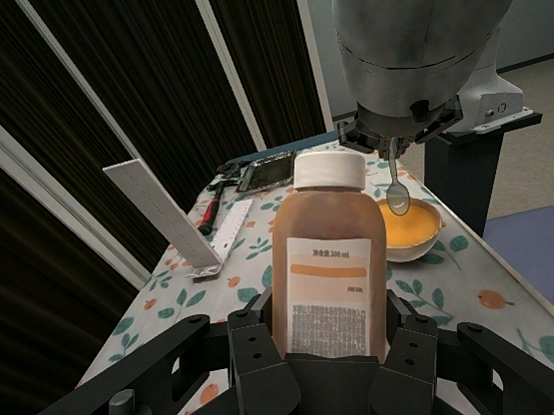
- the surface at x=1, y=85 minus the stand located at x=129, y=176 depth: 15.6 centimetres
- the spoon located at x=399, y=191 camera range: 29.7 centimetres
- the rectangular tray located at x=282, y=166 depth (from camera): 78.8 centimetres
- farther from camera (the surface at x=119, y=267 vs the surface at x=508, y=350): the surface at x=119, y=267
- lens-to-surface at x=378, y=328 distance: 10.6 centimetres
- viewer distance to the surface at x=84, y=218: 51.5 centimetres
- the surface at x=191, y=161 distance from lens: 115.9 centimetres
